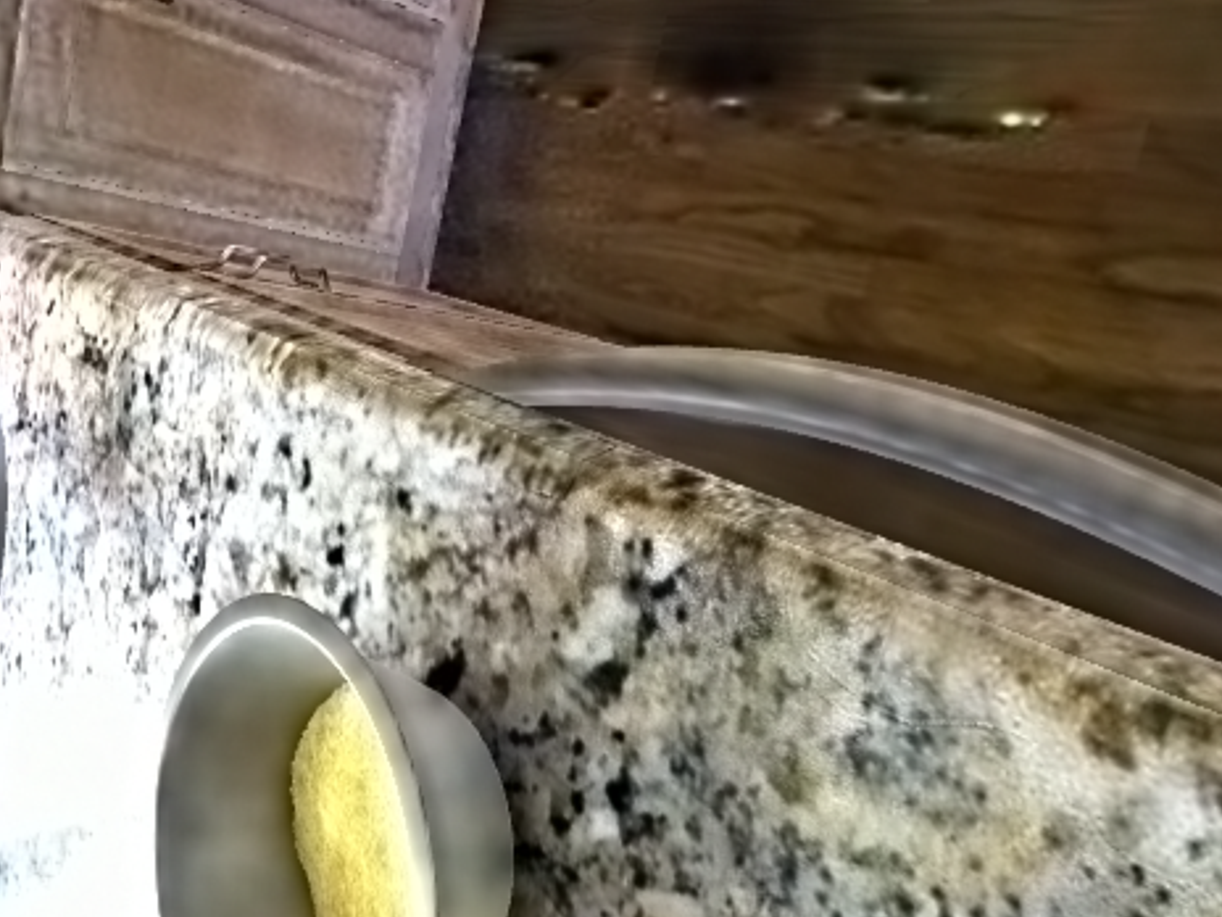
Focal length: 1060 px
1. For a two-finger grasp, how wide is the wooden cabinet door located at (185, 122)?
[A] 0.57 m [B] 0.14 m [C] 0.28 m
[C]
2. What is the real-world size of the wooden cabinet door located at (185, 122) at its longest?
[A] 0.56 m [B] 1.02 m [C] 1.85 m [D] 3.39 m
[A]
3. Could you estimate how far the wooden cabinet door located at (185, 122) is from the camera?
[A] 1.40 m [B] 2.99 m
[A]
